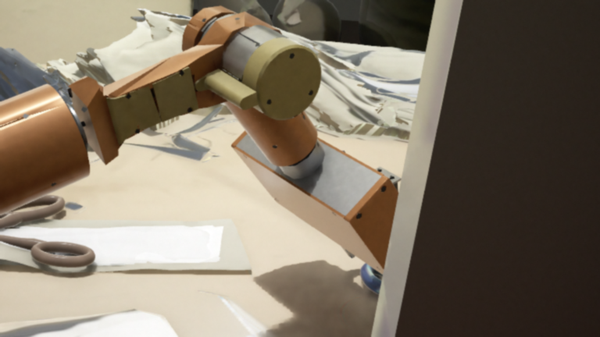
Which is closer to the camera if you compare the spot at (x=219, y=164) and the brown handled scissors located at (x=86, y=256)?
brown handled scissors located at (x=86, y=256)
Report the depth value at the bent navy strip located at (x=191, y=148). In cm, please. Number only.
106.4
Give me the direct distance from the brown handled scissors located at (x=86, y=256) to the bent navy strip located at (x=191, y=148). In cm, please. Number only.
32.7
